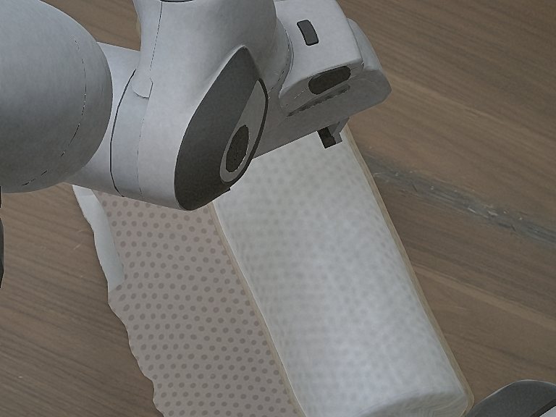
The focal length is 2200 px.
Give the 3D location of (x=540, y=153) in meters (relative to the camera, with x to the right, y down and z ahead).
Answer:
(0.224, -0.047, 1.877)

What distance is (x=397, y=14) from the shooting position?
6.366 feet

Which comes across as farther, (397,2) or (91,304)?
(397,2)

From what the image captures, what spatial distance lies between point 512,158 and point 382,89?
311 mm

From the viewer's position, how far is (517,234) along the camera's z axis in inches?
72.03

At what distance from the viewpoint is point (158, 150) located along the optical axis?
4.565ft

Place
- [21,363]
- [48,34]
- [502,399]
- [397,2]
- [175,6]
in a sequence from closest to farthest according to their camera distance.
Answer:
[502,399] → [48,34] → [175,6] → [21,363] → [397,2]

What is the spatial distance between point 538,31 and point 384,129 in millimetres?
184

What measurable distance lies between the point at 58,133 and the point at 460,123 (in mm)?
776

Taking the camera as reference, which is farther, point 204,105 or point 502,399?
point 204,105

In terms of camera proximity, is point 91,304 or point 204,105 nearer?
point 204,105

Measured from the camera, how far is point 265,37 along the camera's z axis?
4.764 ft

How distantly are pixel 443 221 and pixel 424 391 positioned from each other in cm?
25.2

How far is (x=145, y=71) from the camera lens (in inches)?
54.99

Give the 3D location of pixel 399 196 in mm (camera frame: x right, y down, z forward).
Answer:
(101, -10, 1836)

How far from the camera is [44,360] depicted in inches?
67.45

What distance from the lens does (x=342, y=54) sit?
152.2cm

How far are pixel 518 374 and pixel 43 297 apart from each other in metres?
0.384

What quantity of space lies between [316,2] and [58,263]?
353mm

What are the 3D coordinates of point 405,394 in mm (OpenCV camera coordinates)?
(93, 136, 1604)

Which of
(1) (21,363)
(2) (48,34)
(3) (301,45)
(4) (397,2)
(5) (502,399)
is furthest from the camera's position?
(4) (397,2)

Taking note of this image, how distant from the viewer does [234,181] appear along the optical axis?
4.706ft

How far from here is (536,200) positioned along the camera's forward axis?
185.0 cm
